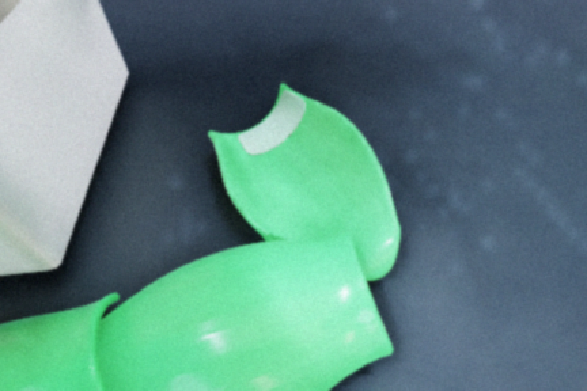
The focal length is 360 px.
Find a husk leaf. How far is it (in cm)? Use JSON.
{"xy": [322, 178], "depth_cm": 8.9}
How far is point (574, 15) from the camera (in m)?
0.162
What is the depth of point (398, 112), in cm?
11.4
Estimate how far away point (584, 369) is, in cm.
6.6
